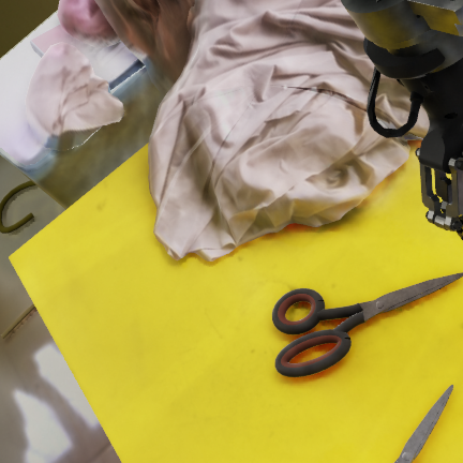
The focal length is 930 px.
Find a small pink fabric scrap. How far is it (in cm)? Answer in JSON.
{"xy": [63, 100], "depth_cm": 108.7}
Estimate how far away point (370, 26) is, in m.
0.540
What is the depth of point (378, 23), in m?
0.533
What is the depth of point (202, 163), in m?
0.956
